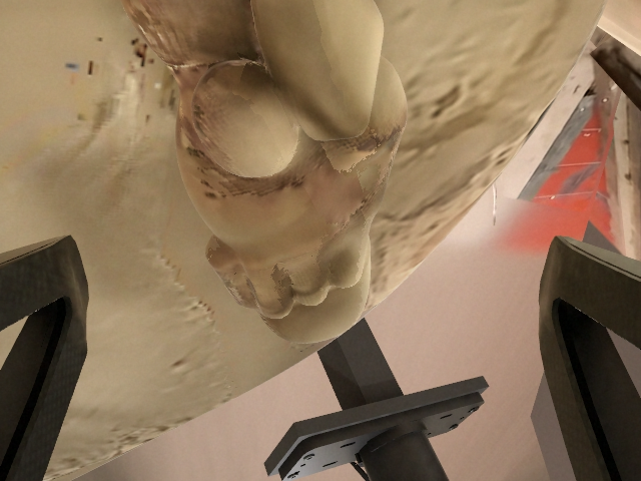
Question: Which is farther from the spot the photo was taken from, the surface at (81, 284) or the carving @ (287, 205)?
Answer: That would be the carving @ (287, 205).

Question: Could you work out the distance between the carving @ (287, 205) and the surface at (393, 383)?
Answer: It comes to 40.8cm.

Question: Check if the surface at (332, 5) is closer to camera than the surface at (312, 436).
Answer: yes

